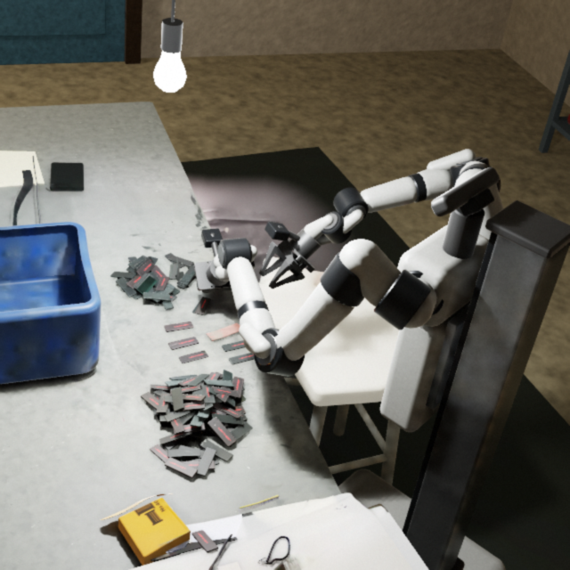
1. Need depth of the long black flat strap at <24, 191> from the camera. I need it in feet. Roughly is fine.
8
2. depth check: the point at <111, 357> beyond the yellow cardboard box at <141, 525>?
yes
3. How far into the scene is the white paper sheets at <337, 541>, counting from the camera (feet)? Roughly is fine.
6
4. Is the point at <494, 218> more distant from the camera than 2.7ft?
yes
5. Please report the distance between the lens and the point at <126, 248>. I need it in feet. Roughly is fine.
8
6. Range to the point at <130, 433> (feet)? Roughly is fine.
6
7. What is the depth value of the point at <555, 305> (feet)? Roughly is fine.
12
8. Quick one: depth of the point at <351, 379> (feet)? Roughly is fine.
7
